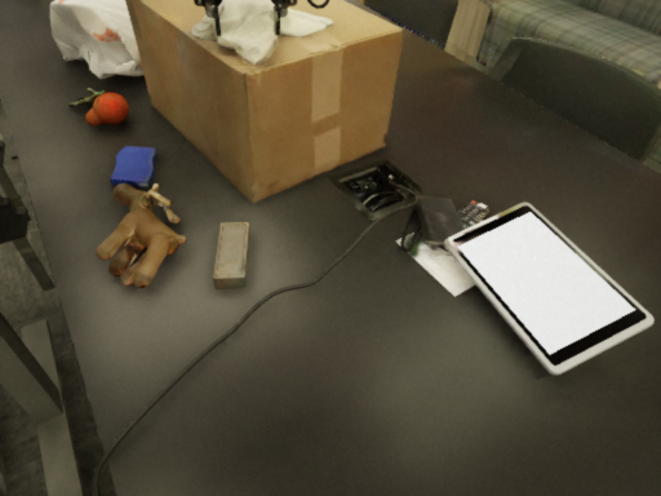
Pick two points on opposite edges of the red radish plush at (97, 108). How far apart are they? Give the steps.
Real span ≈ 7.7 cm
Edges: (95, 126), (101, 91)
Span in pixels = √((101 - 95)² + (126 - 91)²) = 36 px
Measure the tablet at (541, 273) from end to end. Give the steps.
Real span ≈ 27.3 cm
Edges: (493, 215), (605, 350)
Span in pixels = √((605 - 493)² + (350 - 215)²) = 175 px
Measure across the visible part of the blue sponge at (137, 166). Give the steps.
Real span ≈ 7.4 cm
Edges: (116, 165), (154, 168)
Span in pixels = √((154 - 116)² + (168 - 165)²) = 38 px
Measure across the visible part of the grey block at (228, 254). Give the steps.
Real span ≈ 5.3 cm
Edges: (215, 254), (247, 256)
Span in pixels = √((247 - 215)² + (256 - 254)²) = 32 px
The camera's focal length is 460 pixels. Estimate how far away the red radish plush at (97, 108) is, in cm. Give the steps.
Distance from the camera = focal length × real span / span in pixels = 460 × 7.7 / 36 = 98.4 cm
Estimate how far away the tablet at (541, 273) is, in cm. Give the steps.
Distance from the camera = focal length × real span / span in pixels = 460 × 27.3 / 175 = 71.8 cm
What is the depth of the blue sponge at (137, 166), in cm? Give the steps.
Distance from the camera = focal length × real span / span in pixels = 460 × 7.4 / 38 = 89.6 cm
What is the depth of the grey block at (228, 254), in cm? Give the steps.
Distance from the camera = focal length × real span / span in pixels = 460 × 5.3 / 32 = 76.2 cm
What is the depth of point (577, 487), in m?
0.567
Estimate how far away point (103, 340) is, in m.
0.672
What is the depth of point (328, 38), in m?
0.825
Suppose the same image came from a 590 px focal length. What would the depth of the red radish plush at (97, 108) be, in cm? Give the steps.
Distance from the camera = focal length × real span / span in pixels = 590 × 7.7 / 36 = 126.2 cm
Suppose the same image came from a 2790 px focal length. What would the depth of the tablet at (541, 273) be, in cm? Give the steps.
Distance from the camera = focal length × real span / span in pixels = 2790 × 27.3 / 175 = 435.2 cm
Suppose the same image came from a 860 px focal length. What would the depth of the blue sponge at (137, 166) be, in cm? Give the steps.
Distance from the camera = focal length × real span / span in pixels = 860 × 7.4 / 38 = 167.5 cm
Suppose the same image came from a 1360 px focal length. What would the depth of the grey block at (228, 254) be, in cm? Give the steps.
Distance from the camera = focal length × real span / span in pixels = 1360 × 5.3 / 32 = 225.2 cm
